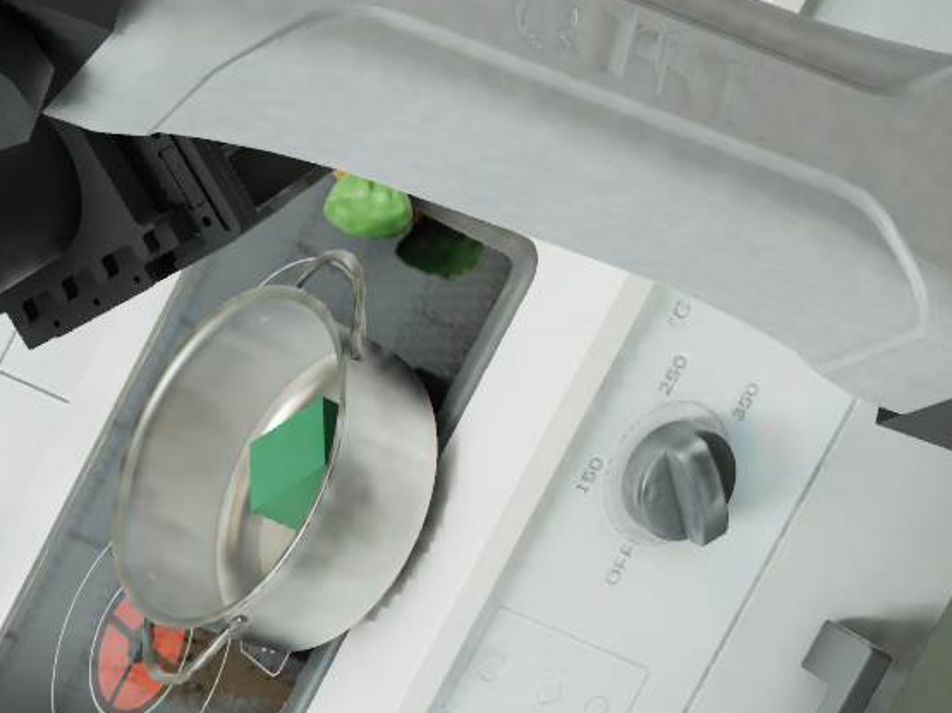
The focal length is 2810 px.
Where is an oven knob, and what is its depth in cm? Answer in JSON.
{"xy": [689, 468], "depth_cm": 93.2}
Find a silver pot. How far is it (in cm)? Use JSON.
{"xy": [365, 511], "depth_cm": 91.0}
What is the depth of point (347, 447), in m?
0.903
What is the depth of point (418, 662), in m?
0.925
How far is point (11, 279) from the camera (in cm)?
83.2
